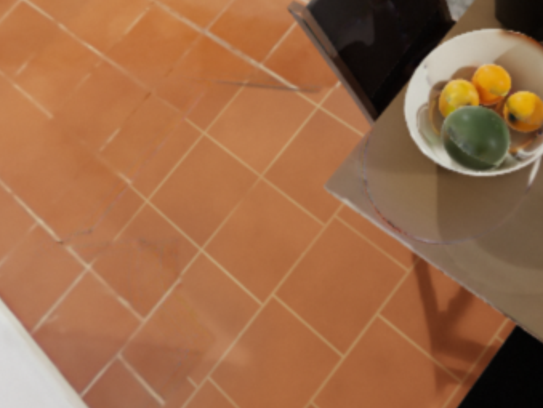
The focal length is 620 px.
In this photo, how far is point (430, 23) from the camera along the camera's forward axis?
4.464 ft

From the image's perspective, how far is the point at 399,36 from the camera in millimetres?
1292

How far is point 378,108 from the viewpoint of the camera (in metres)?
1.379

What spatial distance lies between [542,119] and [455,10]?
3.549 ft

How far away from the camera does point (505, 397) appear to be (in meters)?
1.100

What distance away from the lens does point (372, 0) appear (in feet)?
3.891

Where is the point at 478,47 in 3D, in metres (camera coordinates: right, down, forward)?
(0.338, -0.256, 0.971)

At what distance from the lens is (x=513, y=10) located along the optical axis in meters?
0.964

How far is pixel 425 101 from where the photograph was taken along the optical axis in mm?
998

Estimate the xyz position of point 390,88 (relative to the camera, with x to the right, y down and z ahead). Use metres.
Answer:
(0.273, -0.263, 1.383)

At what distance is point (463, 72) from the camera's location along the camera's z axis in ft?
3.306

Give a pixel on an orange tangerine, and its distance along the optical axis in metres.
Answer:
[529, 111], 0.907 metres

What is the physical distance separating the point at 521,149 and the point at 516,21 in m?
0.222
